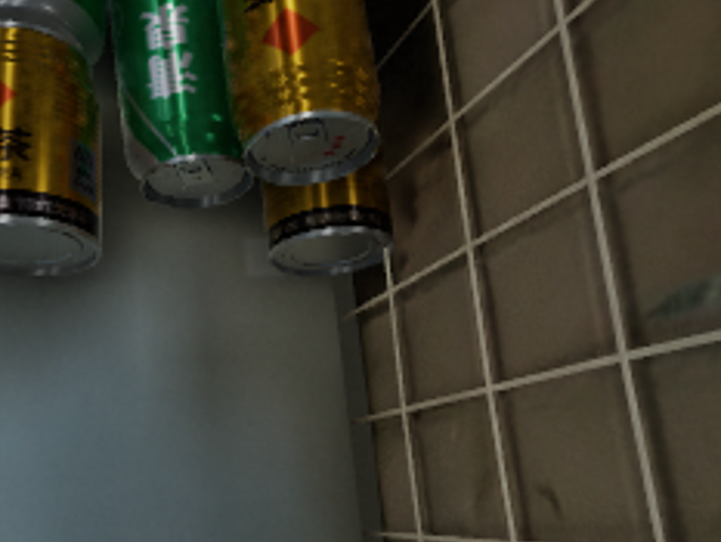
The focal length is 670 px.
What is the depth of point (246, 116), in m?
0.274
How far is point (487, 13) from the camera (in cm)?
28.9
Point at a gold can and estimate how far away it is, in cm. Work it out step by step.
Position in the image: (295, 17)
Edges: (223, 58), (370, 40)
Span in pixels = sqrt((370 - 223)**2 + (58 - 40)**2) = 148 px
Real span ~ 6.2 cm
Depth = focal length * real span / span in pixels = 670 * 6.2 / 148 = 28.1 cm
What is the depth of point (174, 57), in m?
0.300
